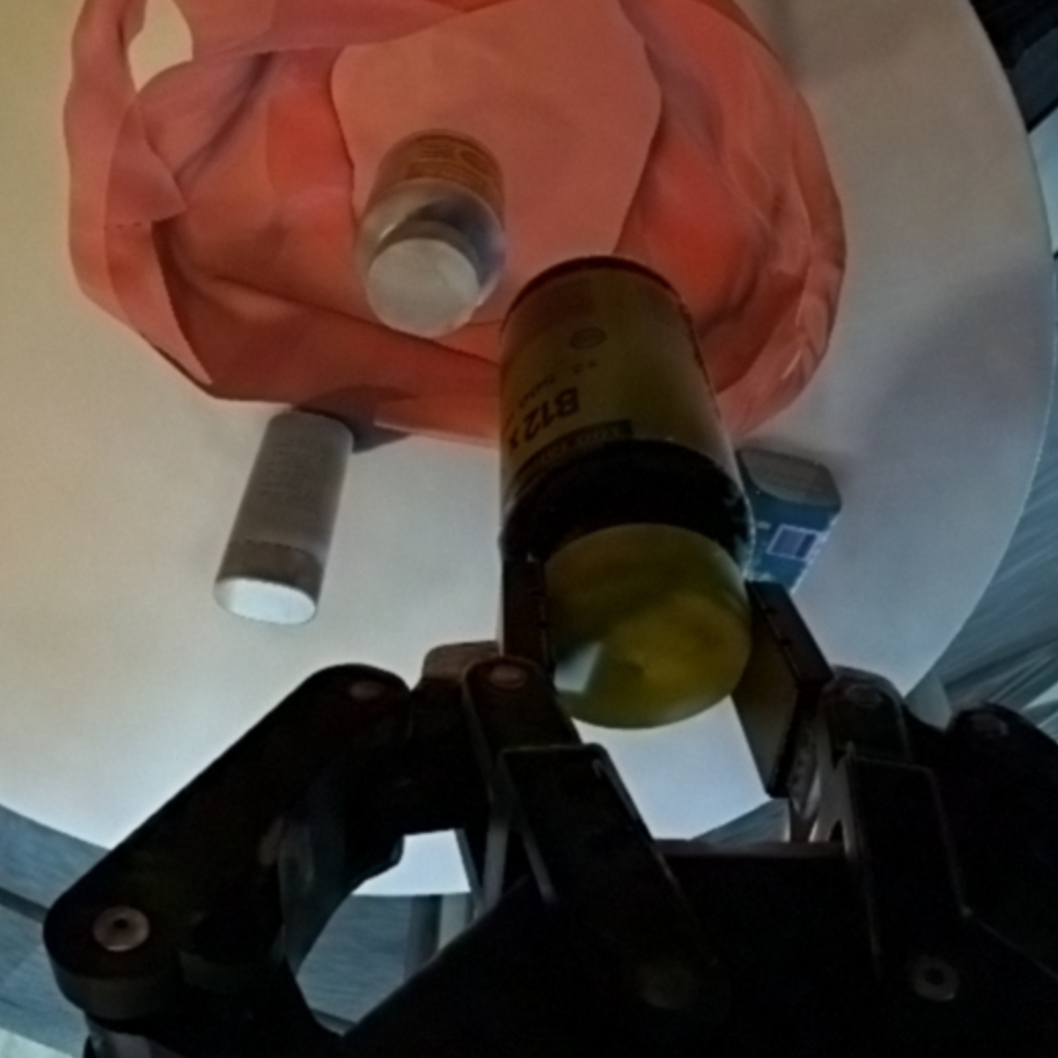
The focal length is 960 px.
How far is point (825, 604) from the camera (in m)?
0.543
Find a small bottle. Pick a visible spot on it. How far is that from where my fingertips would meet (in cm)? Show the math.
Where the fingertips would meet: at (635, 618), depth ~ 17.0 cm
Small bottle: at (277, 508), depth ~ 41.7 cm
Ahead = object depth - fingertip depth = 41.7 - 17.0 = 24.7 cm
Right of the fingertips ~ -10.7 cm
Down from the fingertips ~ -4.0 cm
Distance = sqrt(ahead**2 + right**2 + down**2) = sqrt(24.7**2 + (-10.7)**2 + (-4.0)**2) = 27.2 cm
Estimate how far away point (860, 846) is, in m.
0.087
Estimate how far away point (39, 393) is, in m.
0.470
